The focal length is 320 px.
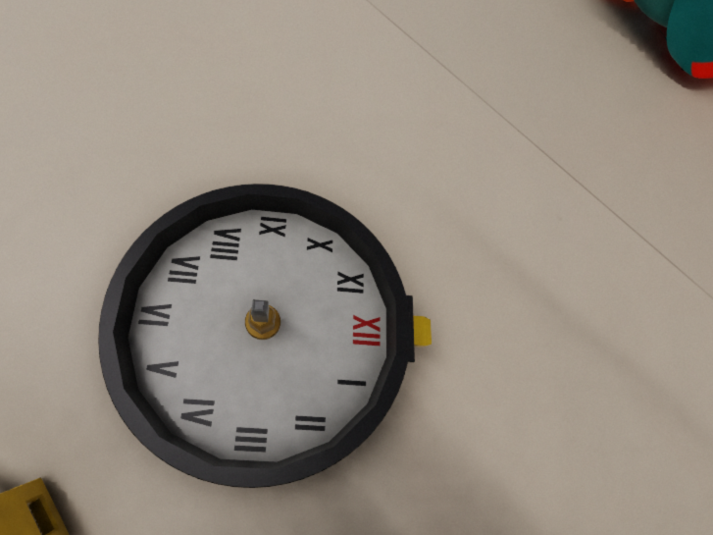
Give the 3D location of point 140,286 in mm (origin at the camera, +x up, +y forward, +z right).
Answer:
(-7, 98, -75)

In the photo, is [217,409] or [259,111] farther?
[259,111]

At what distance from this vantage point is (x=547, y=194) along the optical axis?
17.5cm

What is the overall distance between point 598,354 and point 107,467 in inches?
7.53

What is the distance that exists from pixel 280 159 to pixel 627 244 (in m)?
0.165

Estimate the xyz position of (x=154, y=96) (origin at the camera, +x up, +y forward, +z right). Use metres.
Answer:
(0.078, 0.145, -0.097)

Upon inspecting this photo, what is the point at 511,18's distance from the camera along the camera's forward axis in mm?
221

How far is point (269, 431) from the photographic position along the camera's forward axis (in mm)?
92

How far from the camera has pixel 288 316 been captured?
0.107m

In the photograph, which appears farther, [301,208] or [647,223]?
[647,223]

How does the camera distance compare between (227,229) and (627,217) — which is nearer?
(227,229)

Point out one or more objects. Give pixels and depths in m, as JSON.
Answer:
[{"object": "dial", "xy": [237, 319], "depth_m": 0.102}]

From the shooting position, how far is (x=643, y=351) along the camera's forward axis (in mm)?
153

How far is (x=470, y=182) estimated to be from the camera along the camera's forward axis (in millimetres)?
168

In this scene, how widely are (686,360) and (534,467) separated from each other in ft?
0.281

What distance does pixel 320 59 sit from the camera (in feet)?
0.580

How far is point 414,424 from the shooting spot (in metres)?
0.118

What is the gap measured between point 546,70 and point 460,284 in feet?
0.469
